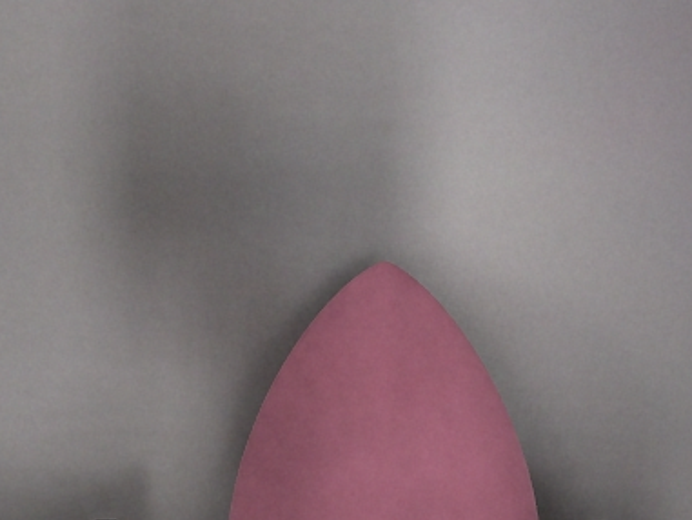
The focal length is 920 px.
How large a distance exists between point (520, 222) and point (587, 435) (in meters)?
0.033

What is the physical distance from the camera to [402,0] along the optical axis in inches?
5.08

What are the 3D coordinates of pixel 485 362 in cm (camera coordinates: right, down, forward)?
(2.0, 1.5, 13.5)

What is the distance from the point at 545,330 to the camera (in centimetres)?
13.5

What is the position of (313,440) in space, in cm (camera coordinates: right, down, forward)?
(-0.4, 2.1, 10.5)

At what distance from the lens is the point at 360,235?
133mm

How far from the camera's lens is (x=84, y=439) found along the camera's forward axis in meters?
0.137

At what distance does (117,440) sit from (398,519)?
54mm

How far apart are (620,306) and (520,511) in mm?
39

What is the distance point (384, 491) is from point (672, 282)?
2.27 inches

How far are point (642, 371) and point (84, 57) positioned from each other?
0.092 metres

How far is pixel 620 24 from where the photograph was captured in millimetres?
130

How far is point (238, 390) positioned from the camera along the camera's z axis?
136mm

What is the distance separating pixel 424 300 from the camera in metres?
0.116

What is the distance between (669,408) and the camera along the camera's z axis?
0.446 ft

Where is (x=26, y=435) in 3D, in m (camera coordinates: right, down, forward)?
(-0.048, 0.027, 0.137)

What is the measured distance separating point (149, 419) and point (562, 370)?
2.40 inches

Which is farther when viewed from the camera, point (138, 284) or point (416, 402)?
point (138, 284)

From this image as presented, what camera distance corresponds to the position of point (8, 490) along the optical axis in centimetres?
13.8

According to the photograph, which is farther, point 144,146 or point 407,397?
point 144,146

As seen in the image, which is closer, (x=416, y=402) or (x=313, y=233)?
(x=416, y=402)
